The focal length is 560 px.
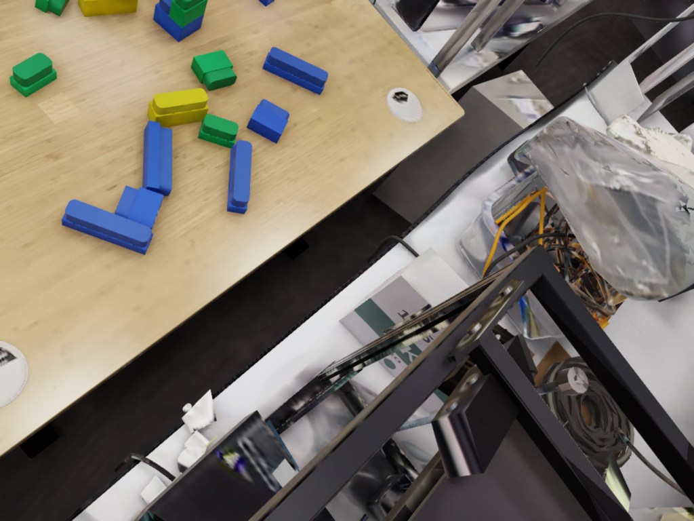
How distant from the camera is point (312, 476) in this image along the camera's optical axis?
0.313 meters

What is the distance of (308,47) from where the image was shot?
1202mm

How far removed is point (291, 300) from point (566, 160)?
1118 mm

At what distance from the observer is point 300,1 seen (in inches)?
49.02

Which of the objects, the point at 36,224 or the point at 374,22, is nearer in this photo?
the point at 36,224

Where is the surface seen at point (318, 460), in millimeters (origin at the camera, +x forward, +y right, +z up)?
(322, -16, -115)

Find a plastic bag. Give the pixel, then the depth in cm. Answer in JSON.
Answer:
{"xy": [598, 176], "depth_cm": 81.4}

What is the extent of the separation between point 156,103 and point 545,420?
0.791 meters

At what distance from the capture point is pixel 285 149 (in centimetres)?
107.5

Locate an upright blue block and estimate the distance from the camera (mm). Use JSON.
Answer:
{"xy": [240, 197], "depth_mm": 949}

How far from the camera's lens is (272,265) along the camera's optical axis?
5.961 ft

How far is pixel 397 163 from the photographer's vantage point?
117.9 centimetres

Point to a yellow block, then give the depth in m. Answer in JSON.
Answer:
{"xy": [174, 108], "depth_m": 0.948}

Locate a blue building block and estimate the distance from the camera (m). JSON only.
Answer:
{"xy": [106, 228], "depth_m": 0.836}

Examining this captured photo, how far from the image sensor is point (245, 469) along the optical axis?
2.265 feet

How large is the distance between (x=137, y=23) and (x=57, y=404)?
697mm

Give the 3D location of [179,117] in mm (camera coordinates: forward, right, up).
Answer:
(977, -292, 248)

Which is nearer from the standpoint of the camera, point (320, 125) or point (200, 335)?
point (320, 125)

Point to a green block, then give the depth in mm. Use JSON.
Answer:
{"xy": [221, 69], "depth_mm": 1047}

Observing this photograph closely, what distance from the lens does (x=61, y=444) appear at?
4.569 feet

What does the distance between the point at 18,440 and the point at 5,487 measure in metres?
0.759

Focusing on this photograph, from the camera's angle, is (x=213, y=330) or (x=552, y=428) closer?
(x=552, y=428)
